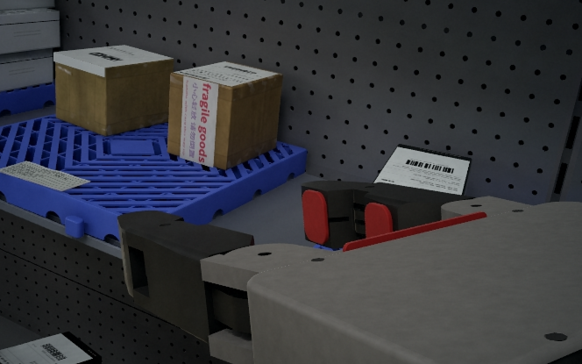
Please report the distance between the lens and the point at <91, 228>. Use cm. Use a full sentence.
From the look of it, the point at <91, 228> is 63.5 cm from the camera.

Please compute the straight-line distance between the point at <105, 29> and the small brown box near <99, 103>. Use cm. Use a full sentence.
The estimated distance from the small brown box near <99, 103> to the point at <105, 29> is 20.2 cm.

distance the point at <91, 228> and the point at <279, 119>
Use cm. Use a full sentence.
The direct distance between the point at <91, 228> and the point at <279, 119> works out to 30.3 cm.

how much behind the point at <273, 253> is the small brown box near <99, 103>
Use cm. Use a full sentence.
The depth of the small brown box near <99, 103> minus the depth of the point at <273, 253> comes out to 52.0 cm.

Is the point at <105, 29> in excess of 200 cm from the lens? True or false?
False.

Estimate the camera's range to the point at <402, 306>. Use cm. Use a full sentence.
Measured from the camera, the point at <402, 306> is 19.6 cm away.

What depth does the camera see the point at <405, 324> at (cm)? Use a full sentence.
Measured from the camera, the point at <405, 324> is 18.2 cm away.

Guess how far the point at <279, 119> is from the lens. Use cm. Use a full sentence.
From where the picture was taken, the point at <279, 119> is about 85.6 cm away.

